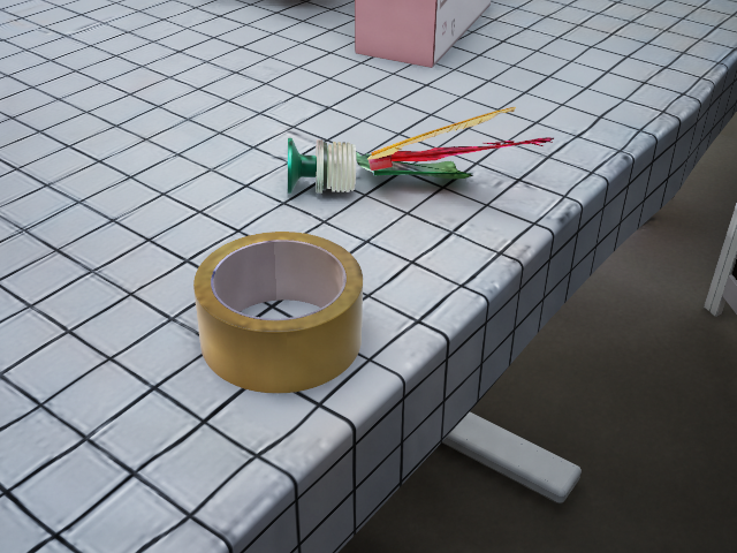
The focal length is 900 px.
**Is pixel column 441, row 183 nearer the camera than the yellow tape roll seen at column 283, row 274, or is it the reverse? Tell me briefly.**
The yellow tape roll seen at column 283, row 274 sits closer.

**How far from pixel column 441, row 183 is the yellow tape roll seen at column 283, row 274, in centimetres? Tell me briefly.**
Best guess: 19 centimetres.

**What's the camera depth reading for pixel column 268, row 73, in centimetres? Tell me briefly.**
About 85 centimetres.

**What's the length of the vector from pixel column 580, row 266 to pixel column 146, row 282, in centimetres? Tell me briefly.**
The distance is about 35 centimetres.

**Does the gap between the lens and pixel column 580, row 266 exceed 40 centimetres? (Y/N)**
Y.

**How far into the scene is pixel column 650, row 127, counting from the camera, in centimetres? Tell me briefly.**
The depth is 78 centimetres.

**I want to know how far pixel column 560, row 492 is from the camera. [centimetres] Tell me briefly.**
The depth is 135 centimetres.

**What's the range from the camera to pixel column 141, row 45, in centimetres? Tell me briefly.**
It's about 90 centimetres away.

